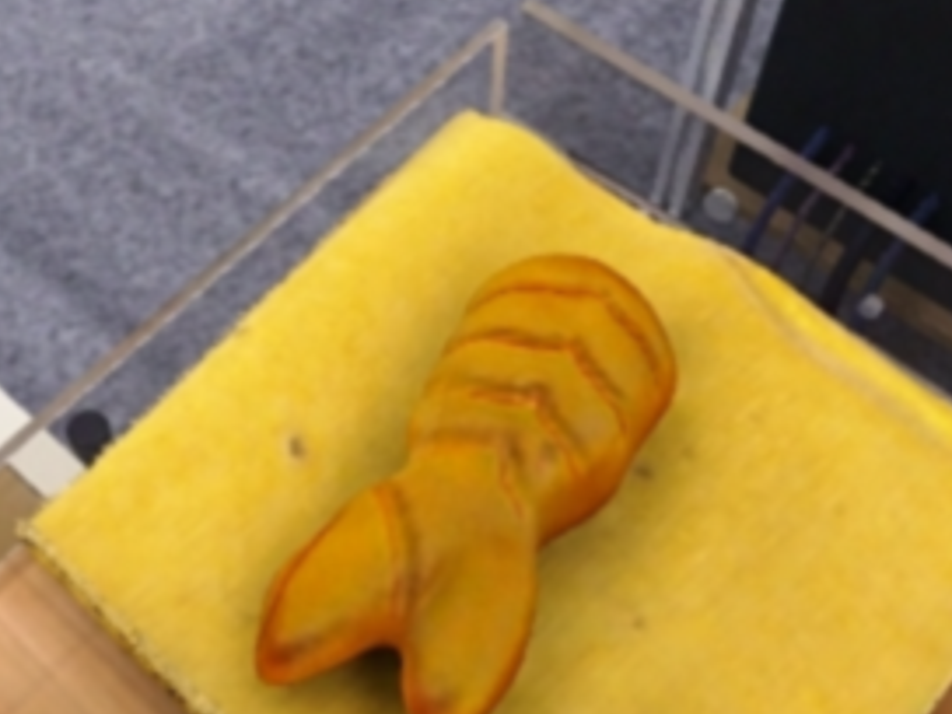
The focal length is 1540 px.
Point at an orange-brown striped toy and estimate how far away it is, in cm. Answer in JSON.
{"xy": [481, 456], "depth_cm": 19.4}
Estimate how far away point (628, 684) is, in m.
0.196
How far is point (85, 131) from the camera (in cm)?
104.8
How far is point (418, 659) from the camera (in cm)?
18.7
